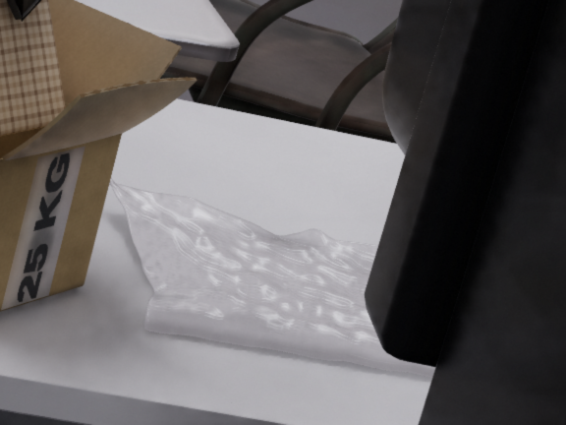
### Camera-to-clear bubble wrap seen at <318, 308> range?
174 centimetres

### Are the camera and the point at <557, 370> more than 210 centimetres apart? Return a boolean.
False

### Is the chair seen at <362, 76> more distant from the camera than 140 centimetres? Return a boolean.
True

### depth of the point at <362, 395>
165 centimetres

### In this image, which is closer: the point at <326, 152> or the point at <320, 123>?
The point at <326, 152>

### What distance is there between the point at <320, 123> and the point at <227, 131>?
120 centimetres

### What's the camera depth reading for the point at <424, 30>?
110 centimetres

